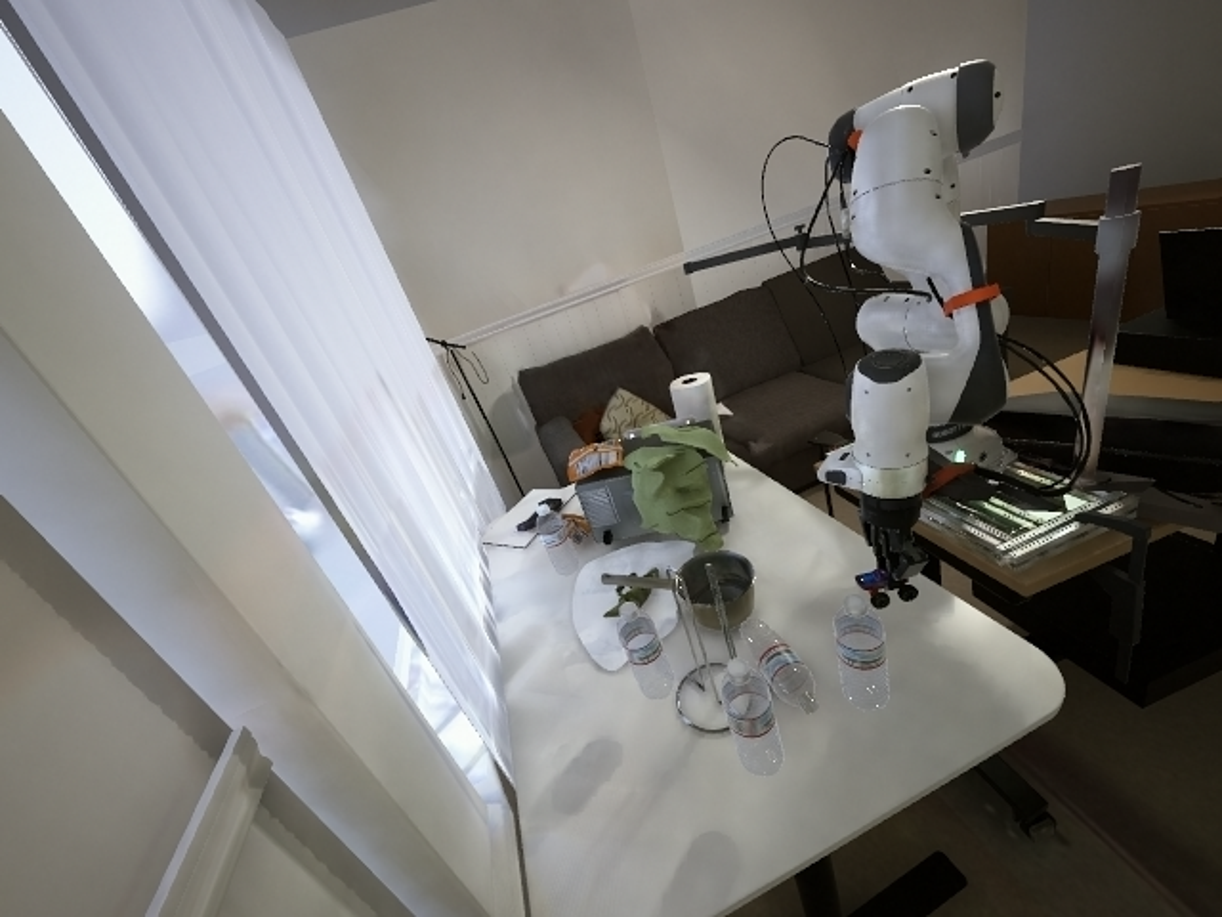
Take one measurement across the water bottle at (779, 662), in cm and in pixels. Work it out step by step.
Real size: about 17.9 cm
Edge pixels: (749, 617), (812, 712)
Size in the image = sqrt((812 - 749)^2 + (712 - 617)^2) = 114 px
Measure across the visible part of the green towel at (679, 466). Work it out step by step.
Real size: about 25.9 cm
Edge pixels: (667, 534), (687, 426)
Size in the image = sqrt((687 - 667)^2 + (534 - 426)^2) = 110 px
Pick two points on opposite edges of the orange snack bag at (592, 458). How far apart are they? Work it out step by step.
Real size: about 14.6 cm
Edge pixels: (569, 467), (622, 449)
Size in the image = sqrt((622 - 569)^2 + (467 - 449)^2) = 56 px
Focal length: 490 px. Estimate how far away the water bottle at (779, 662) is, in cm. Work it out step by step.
Depth = focal length * real size / size in the image = 490 * 17.9 / 114 = 76.9 cm
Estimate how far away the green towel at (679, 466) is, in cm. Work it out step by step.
Depth = focal length * real size / size in the image = 490 * 25.9 / 110 = 115.4 cm
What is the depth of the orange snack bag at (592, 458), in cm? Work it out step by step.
Depth = focal length * real size / size in the image = 490 * 14.6 / 56 = 127.8 cm
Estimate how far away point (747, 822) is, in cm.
63.6
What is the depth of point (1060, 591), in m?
1.339
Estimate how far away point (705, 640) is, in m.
0.911
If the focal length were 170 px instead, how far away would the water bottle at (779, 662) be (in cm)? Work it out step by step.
Depth = focal length * real size / size in the image = 170 * 17.9 / 114 = 26.7 cm
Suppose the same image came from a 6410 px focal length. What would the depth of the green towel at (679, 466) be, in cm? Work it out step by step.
Depth = focal length * real size / size in the image = 6410 * 25.9 / 110 = 1509.3 cm
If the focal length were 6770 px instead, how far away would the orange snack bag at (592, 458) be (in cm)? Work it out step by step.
Depth = focal length * real size / size in the image = 6770 * 14.6 / 56 = 1765.0 cm
